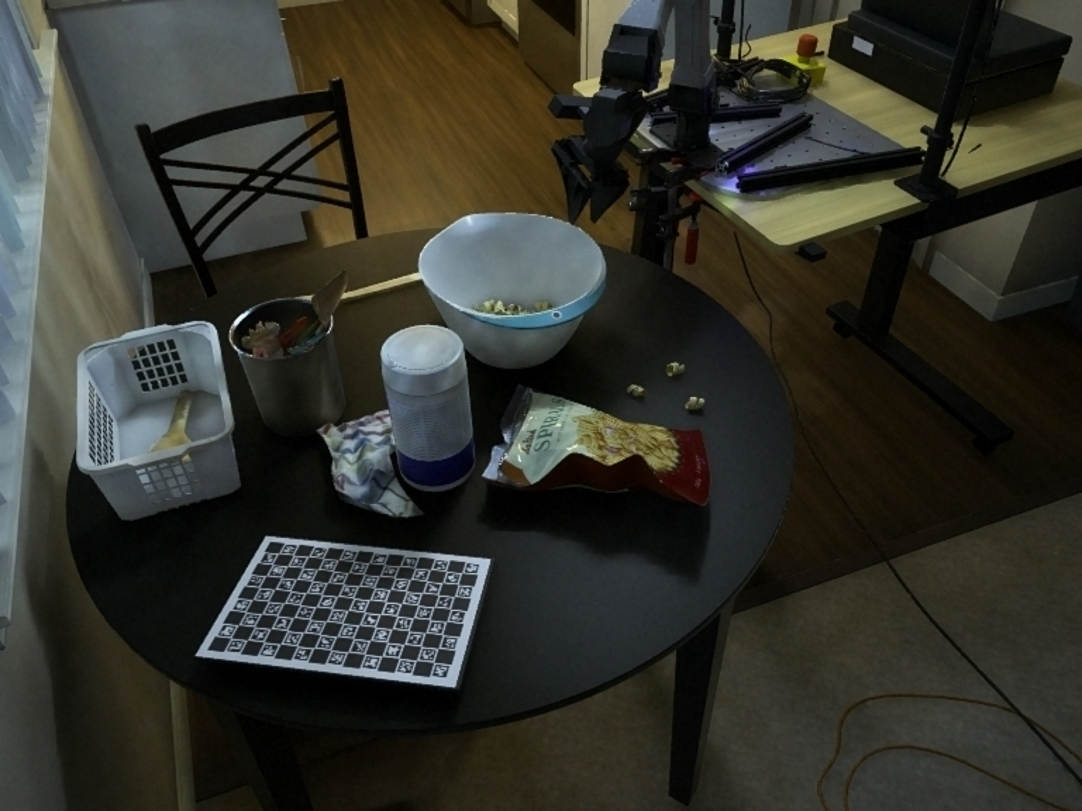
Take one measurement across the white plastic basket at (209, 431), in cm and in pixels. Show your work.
Physical size ≈ 19.6 cm
Edges: (76, 435), (230, 406)
Apparent size = √((230 - 76)² + (435 - 406)²) = 157 px
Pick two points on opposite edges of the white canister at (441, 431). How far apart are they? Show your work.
Physical size ≈ 10.5 cm
Edges: (393, 437), (471, 428)
Apparent size = √((471 - 393)² + (437 - 428)²) = 79 px
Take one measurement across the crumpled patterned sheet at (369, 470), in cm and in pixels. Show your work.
Physical size ≈ 8.5 cm
Edges: (333, 483), (391, 463)
Apparent size = √((391 - 333)² + (483 - 463)²) = 61 px
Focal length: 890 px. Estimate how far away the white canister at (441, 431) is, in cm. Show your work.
Depth = focal length × physical size / apparent size = 890 × 10.5 / 79 = 118.3 cm
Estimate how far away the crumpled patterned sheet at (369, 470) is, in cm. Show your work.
Depth = focal length × physical size / apparent size = 890 × 8.5 / 61 = 124.0 cm
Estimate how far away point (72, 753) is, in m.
1.12
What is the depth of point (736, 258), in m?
3.07
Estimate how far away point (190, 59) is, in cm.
265.3
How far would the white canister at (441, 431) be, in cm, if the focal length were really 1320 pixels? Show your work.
Depth = focal length × physical size / apparent size = 1320 × 10.5 / 79 = 175.4 cm
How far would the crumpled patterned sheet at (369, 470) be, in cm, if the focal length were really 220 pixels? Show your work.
Depth = focal length × physical size / apparent size = 220 × 8.5 / 61 = 30.7 cm
